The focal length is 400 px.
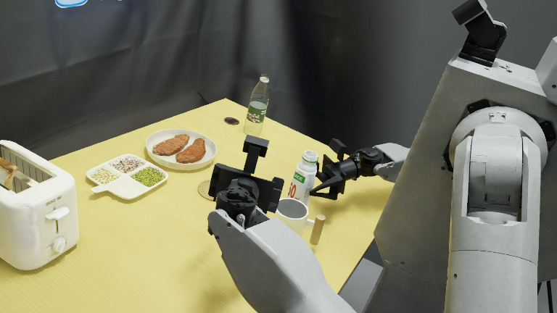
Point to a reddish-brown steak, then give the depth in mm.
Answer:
(184, 156), 1199 mm

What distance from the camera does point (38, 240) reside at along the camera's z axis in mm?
737

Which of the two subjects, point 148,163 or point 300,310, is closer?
point 300,310

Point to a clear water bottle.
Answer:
(254, 122)

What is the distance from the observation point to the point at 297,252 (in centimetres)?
57.4

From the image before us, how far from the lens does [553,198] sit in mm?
726

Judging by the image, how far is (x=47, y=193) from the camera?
723mm

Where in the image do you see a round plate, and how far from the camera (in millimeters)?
(157, 135), 1261 millimeters

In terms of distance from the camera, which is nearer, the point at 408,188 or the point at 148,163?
the point at 408,188

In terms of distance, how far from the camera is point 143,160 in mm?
1134

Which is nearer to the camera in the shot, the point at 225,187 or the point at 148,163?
the point at 225,187

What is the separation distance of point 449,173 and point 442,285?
27.2 cm

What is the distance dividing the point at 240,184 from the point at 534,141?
19.18 inches

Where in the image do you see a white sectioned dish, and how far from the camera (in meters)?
[119,185], 1.037 meters

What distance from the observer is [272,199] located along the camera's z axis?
0.761m

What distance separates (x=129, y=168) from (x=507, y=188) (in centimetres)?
89.8

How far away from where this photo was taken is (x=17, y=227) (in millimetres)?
704

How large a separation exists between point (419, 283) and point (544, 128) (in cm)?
42.7

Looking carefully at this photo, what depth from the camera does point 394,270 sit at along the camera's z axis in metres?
0.935

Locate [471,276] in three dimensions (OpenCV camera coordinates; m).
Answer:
(0.262, 0.163, 0.545)

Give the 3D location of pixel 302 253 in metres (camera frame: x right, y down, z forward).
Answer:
(0.034, 0.140, 0.578)
